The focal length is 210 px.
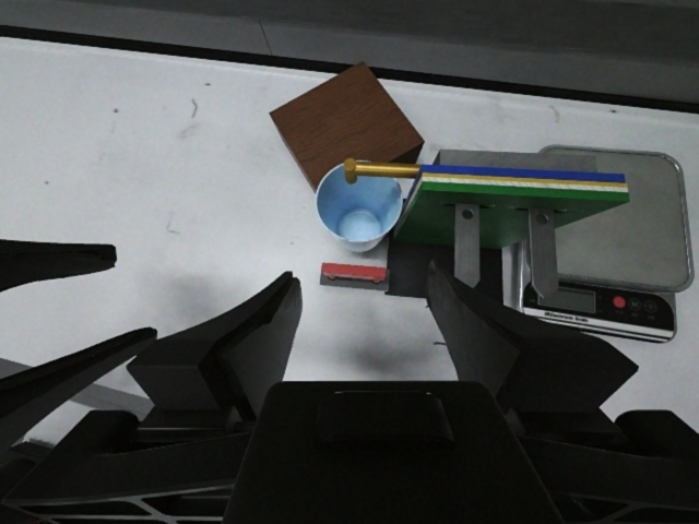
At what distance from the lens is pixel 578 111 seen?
273 millimetres

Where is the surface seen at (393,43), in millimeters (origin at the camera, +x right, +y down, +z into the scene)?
(56, -276, 265)

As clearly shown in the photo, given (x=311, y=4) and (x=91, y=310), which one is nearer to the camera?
(x=311, y=4)

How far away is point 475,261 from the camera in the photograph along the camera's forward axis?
0.452ft

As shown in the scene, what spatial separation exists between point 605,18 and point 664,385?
36.7 centimetres

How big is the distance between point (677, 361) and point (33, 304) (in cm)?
75.3

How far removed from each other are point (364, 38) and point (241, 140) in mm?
206

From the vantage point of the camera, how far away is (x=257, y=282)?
0.847 ft

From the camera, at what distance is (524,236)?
19.4 centimetres

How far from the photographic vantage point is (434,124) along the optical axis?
0.924 feet

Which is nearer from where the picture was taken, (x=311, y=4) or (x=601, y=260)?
(x=601, y=260)

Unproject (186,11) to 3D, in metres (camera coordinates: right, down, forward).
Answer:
(-0.205, -0.314, 0.263)

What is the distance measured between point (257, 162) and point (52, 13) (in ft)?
1.320

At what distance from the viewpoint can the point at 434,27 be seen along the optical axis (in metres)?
0.229

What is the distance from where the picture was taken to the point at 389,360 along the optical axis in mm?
234

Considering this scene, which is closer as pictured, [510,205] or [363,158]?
[510,205]

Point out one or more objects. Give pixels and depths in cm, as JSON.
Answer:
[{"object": "blue plate", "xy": [613, 178], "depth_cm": 12.6}, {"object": "green plate", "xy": [425, 223], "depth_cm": 18.5}, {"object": "red bar", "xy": [344, 269], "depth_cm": 19.0}]

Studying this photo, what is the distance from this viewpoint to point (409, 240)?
0.242 metres
